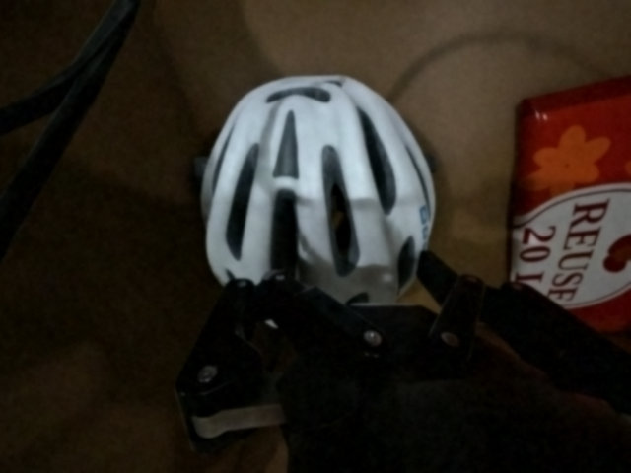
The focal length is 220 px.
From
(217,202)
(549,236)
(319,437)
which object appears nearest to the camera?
(319,437)

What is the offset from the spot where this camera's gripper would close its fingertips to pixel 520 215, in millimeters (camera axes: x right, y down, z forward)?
(175, -35, 50)

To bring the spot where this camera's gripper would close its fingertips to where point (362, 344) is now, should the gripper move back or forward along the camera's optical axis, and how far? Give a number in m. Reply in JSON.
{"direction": "back", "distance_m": 0.103}

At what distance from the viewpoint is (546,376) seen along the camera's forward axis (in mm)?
66

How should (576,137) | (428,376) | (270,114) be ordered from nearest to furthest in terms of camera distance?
(428,376) → (270,114) → (576,137)

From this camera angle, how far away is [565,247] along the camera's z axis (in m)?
0.223

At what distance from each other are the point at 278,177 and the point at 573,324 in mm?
147

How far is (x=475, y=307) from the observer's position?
0.279 feet

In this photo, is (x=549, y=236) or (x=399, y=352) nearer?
(x=399, y=352)

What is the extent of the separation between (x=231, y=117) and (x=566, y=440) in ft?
0.630

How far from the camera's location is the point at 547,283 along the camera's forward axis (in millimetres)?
245

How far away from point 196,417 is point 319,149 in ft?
0.412

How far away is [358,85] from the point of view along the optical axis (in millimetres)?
145

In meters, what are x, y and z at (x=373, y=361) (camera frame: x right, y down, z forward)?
(0.017, 0.037, 0.065)

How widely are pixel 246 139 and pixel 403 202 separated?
0.107 m

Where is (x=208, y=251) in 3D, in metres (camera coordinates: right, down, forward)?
(-0.085, 0.012, 0.176)

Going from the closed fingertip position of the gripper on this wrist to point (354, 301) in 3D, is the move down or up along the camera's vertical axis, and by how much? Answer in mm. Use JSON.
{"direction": "down", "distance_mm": 41}

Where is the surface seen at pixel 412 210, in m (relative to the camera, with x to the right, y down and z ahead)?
(0.064, -0.017, 0.144)

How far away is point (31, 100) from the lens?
0.220 feet

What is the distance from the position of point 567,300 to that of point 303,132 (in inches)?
13.72

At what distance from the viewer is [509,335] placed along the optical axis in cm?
10.8

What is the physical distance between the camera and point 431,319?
8.8 cm

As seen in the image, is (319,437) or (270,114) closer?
(319,437)

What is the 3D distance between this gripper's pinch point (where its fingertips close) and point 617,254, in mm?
274

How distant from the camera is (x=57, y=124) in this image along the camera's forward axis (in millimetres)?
68

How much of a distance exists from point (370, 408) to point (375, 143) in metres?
0.139

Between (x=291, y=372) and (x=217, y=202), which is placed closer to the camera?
(x=291, y=372)
